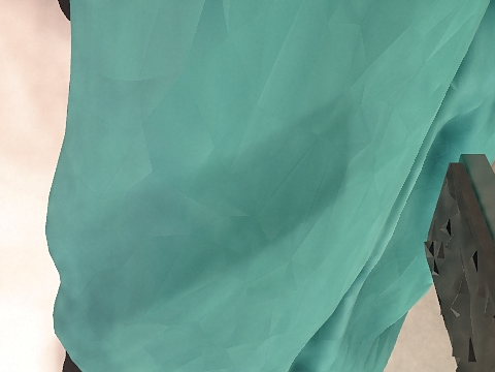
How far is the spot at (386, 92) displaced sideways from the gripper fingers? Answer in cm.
Right 3.6 centimeters.
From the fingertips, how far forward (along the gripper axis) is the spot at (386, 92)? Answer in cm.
2.1 centimeters.
